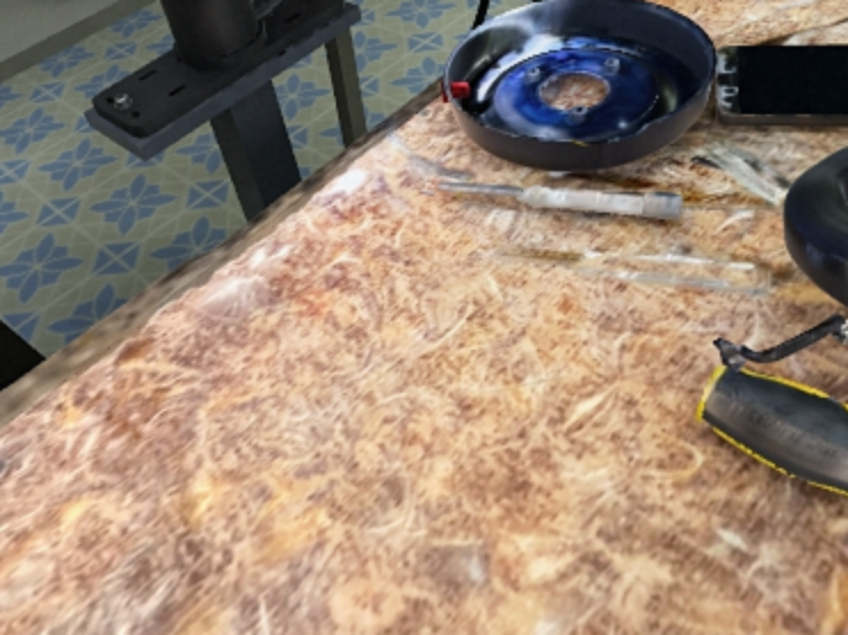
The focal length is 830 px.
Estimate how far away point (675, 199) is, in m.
0.40
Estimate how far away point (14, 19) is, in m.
1.11
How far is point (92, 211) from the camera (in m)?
2.17
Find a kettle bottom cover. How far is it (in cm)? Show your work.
Position in the image: (638, 122)
Opposite edges: (441, 83), (713, 83)
Size in pixels = 713 - 441 = 272 px
True size ~ 15.0 cm
Distance from the camera = focal length * true size / size in pixels = 830 * 15.0 / 272 = 45.8 cm
